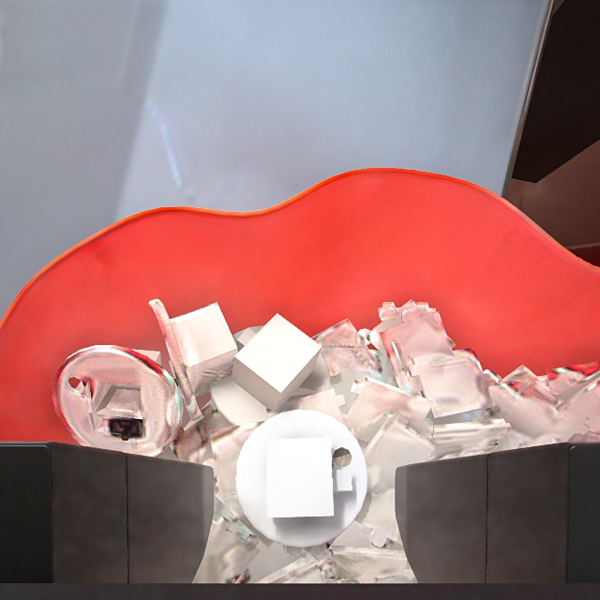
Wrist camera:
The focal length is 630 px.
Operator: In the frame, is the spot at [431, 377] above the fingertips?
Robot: yes
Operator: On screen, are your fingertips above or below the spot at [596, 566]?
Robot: above
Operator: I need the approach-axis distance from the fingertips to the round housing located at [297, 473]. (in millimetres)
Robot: 6
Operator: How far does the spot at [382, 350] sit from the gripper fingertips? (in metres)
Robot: 0.055
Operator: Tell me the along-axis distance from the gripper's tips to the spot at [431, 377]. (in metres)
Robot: 0.031
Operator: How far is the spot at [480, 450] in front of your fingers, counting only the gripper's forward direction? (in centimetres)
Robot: 3.3
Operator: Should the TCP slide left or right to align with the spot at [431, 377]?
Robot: right
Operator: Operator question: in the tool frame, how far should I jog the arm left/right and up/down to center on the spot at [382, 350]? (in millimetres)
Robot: right by 22; up by 23
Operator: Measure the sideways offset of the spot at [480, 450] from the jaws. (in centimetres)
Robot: right by 4.7
